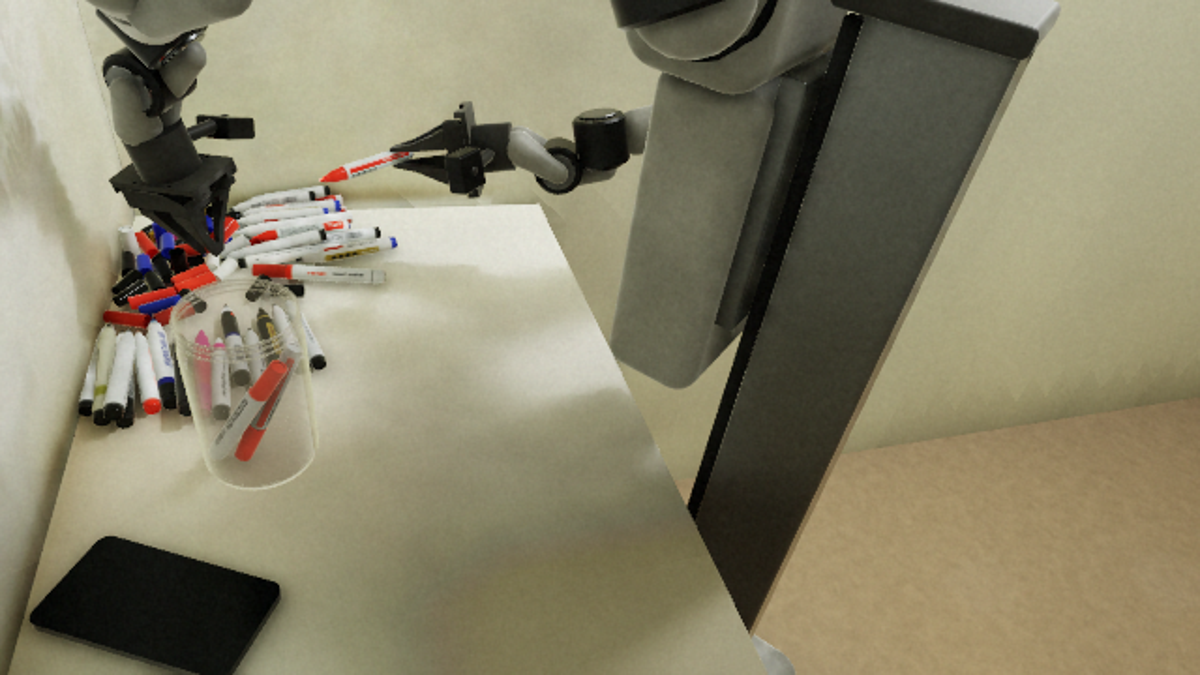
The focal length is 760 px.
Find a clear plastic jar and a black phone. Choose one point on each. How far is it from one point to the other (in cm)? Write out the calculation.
Clear plastic jar: pixel (257, 398), depth ≈ 63.1 cm
Black phone: pixel (212, 634), depth ≈ 58.1 cm
Difference in the image plane ≈ 17.6 cm
Depth difference = 63.1 - 58.1 = 5.0 cm
Straight-line distance = √(difference in the image plane² + depth difference²) = √(17.6² + 5.0²) = 18.3 cm
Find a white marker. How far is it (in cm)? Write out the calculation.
Pixel: (366, 248)
Edge pixels: (296, 260), (397, 241)
Apparent size = √((397 - 296)² + (260 - 241)²) = 103 px
Physical size ≈ 13.0 cm
Depth = focal length · physical size / apparent size = 760 · 13.0 / 103 = 95.9 cm
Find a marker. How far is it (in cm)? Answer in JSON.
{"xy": [299, 239], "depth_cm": 97.9}
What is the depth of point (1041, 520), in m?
1.828
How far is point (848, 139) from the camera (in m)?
0.537
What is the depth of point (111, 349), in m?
0.774
